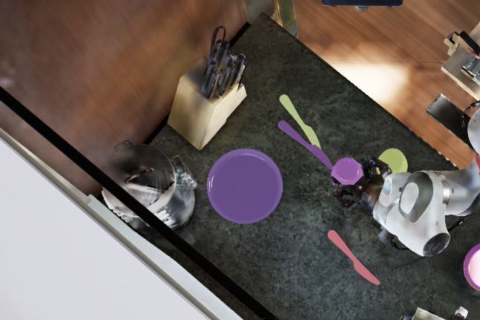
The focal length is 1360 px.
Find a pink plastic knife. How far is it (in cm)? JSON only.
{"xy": [340, 242], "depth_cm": 328.9}
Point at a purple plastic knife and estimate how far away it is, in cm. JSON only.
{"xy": [311, 148], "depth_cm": 333.1}
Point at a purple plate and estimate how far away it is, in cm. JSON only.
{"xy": [230, 181], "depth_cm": 333.1}
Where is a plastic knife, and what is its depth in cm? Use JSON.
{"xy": [311, 135], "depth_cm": 334.1}
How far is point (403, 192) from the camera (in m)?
2.93
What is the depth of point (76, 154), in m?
2.11
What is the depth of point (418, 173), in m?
2.92
